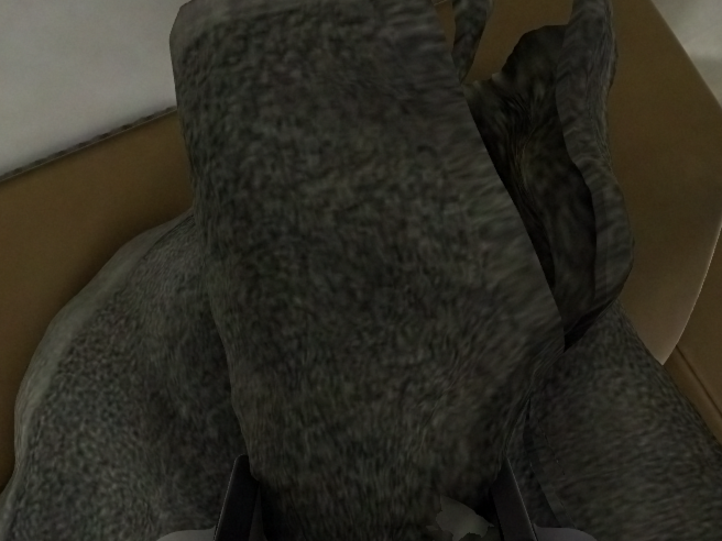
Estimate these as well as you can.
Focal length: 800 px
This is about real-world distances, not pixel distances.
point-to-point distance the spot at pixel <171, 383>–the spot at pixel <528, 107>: 15cm
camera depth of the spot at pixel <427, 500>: 15cm
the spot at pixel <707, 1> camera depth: 52cm
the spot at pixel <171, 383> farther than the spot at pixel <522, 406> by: 4cm
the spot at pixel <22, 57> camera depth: 24cm
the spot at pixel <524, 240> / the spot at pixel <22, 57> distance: 16cm
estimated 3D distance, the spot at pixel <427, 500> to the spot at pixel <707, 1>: 48cm
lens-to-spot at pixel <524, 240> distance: 17cm
